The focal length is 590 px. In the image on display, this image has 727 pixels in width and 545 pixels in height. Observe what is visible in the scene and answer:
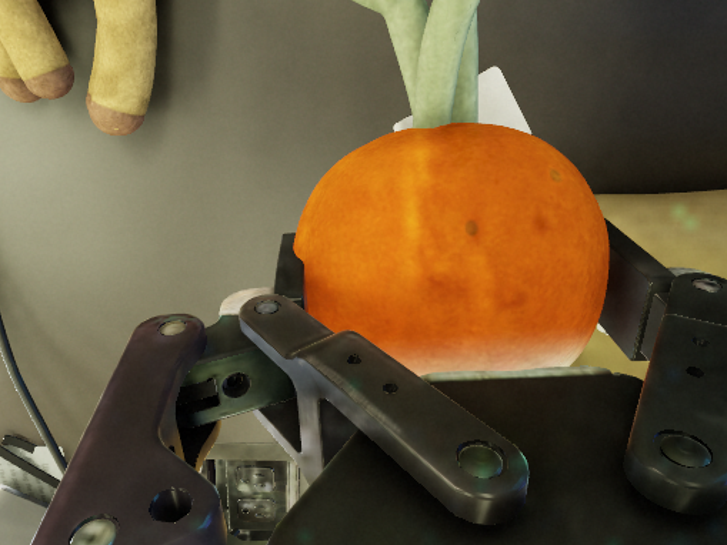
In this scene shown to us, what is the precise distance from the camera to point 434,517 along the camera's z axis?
0.254 ft

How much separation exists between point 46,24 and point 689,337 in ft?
1.107

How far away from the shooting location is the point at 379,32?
0.349 m

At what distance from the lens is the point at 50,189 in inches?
15.23

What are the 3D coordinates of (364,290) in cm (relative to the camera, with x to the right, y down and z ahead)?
(0.0, 0.4, 13.0)

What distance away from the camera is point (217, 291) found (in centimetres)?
43.0

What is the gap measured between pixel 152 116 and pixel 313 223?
0.272 m

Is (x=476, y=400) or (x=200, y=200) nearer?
(x=476, y=400)

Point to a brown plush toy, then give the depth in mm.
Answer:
(10, 0), 289 mm

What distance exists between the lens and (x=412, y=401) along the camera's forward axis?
88 millimetres

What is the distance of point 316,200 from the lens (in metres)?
0.144

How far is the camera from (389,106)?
37.0 centimetres

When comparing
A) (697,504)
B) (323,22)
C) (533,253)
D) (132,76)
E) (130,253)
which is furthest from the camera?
(130,253)

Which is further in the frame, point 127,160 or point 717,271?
point 127,160

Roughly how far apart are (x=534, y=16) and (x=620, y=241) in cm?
24.6

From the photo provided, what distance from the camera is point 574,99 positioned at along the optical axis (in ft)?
1.223

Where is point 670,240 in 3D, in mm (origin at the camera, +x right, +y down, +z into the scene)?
(169, -18, 343)
